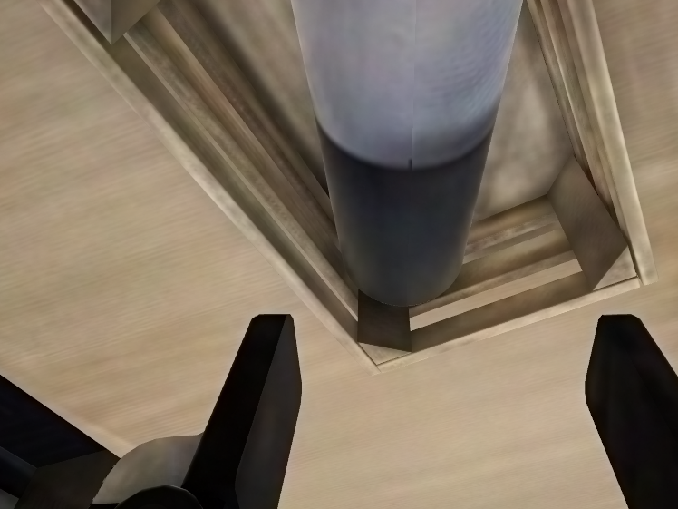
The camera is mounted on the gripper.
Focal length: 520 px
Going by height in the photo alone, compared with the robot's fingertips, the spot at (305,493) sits lower.
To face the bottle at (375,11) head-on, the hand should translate 0.01 metres left and 0.06 metres up.
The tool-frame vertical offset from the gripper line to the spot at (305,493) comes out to 0.28 metres down.
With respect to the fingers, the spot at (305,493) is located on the left.
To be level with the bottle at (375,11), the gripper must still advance 0.01 metres.
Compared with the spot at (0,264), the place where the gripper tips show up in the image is lower.
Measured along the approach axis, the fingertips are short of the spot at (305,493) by 0.16 metres.
